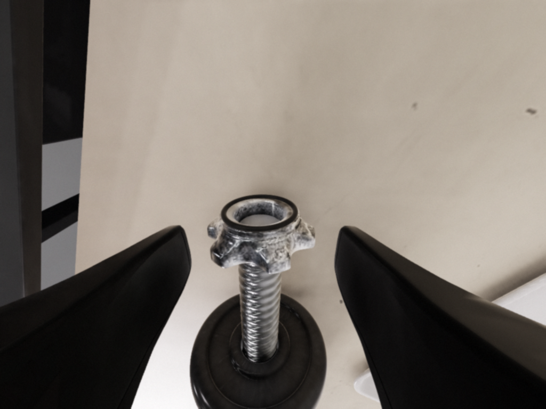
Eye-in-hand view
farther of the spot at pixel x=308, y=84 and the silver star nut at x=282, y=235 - the spot at pixel x=308, y=84
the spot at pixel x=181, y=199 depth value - 0.147m
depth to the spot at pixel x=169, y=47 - 0.108m
